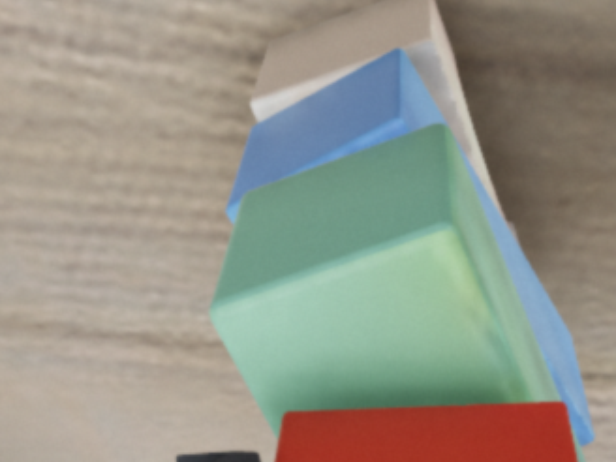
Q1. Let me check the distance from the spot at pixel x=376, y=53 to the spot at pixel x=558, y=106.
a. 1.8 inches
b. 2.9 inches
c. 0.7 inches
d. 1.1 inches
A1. a

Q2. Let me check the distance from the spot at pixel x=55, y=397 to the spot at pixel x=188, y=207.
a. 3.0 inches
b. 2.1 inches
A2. b

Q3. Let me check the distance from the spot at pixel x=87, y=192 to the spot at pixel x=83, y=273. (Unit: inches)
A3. 0.7 inches

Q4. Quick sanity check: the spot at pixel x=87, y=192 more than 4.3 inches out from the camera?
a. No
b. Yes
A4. b

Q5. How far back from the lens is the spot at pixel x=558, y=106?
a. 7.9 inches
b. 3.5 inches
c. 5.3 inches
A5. a

